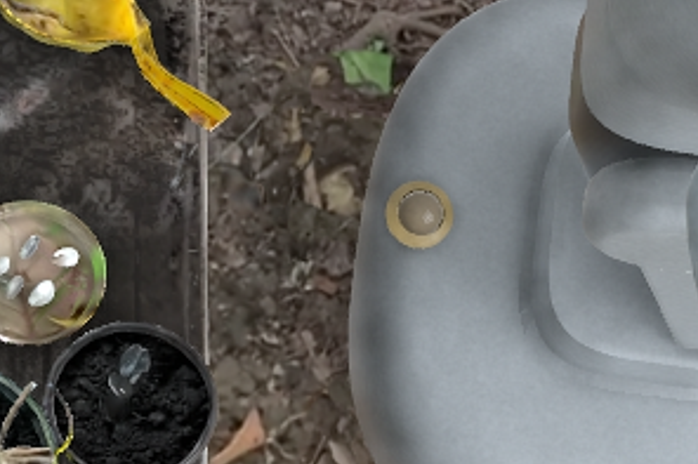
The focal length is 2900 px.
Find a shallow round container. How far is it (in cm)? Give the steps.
Pixel: (53, 232)
Edges: (29, 200), (29, 345)
Size in the image = 345 - 200 = 145 px
Physical size ≈ 11.0 cm
Distance from the camera = focal length · physical size / size in the image = 2900 · 11.0 / 145 = 220.0 cm
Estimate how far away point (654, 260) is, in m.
2.202
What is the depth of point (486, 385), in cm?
265.1
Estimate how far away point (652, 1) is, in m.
1.844
